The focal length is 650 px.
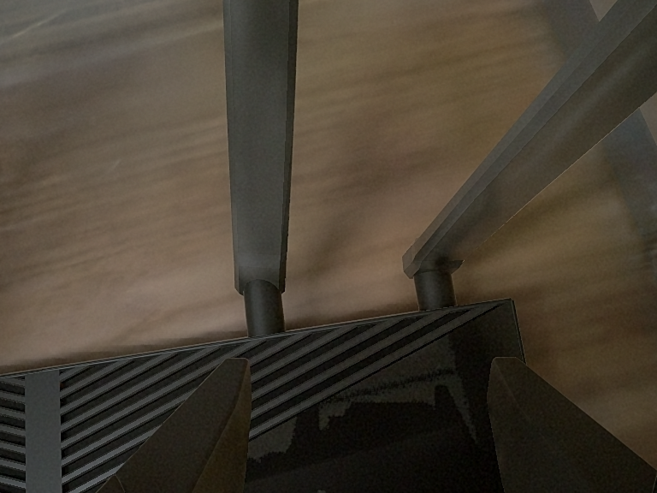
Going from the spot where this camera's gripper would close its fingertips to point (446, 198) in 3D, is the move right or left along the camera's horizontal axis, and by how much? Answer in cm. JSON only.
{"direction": "right", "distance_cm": 3.2}

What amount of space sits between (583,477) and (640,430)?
13.2cm

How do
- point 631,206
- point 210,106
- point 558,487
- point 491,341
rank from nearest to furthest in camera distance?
point 558,487
point 491,341
point 631,206
point 210,106

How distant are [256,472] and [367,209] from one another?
3.72 inches

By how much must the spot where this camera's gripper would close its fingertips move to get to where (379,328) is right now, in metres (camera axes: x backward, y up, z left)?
(-0.058, 0.002, -0.006)

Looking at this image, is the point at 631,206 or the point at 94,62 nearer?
the point at 631,206

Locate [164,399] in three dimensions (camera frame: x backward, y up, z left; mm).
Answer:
(-178, -42, 45)

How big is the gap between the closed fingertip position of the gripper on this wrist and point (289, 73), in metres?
0.073

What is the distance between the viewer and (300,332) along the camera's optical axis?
6.95 inches

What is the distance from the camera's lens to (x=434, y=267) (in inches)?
7.08

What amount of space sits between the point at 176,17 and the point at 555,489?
0.221 meters

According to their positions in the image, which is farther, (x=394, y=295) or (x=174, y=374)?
(x=394, y=295)

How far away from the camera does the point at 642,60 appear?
87 millimetres

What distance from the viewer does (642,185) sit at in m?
0.214

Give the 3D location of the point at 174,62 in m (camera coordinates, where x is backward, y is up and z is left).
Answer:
(-0.245, 0.070, 0.058)

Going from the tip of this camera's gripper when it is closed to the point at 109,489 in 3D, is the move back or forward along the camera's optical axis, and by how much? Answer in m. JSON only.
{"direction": "back", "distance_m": 0.038}

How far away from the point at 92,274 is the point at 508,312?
0.460ft

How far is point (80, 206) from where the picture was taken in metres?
0.233

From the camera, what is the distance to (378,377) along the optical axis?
0.172m

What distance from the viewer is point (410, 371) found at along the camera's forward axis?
0.171 m

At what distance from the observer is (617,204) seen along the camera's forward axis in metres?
0.213

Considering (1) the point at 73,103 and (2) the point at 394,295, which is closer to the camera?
(2) the point at 394,295

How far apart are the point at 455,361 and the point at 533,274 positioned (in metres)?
0.055

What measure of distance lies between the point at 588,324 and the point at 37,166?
199 mm

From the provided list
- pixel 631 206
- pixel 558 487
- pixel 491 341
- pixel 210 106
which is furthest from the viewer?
pixel 210 106

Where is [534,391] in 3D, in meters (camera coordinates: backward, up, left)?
(-0.101, -0.023, -0.032)

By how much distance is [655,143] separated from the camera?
0.218 meters
